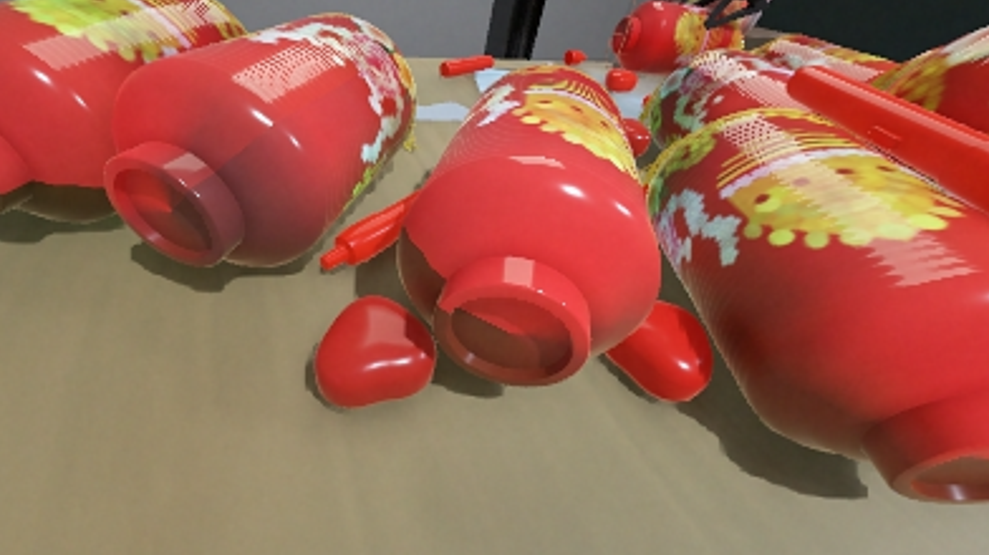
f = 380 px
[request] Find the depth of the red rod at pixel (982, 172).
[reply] Approx. 14.2 cm
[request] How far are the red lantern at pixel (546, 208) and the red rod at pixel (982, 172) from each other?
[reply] Approx. 16.9 cm
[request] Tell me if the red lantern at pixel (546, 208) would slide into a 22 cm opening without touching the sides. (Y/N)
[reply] Y
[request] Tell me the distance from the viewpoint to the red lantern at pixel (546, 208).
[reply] Approx. 12.5 cm
